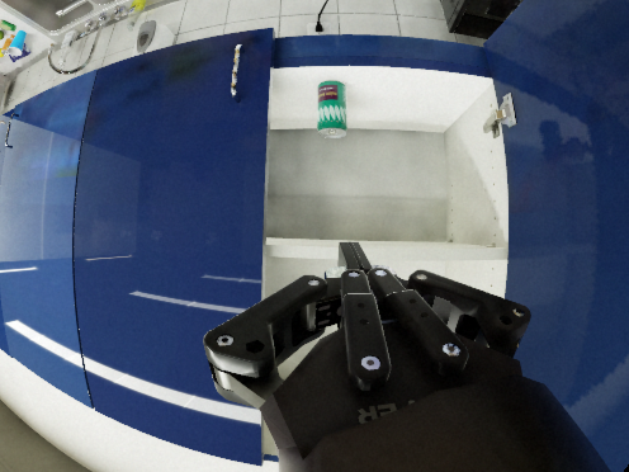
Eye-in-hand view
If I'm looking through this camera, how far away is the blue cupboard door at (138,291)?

Approximately 45.3 centimetres.

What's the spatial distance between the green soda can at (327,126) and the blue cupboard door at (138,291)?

Approximately 45.5 centimetres.

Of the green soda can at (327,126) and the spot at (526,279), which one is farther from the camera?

The green soda can at (327,126).

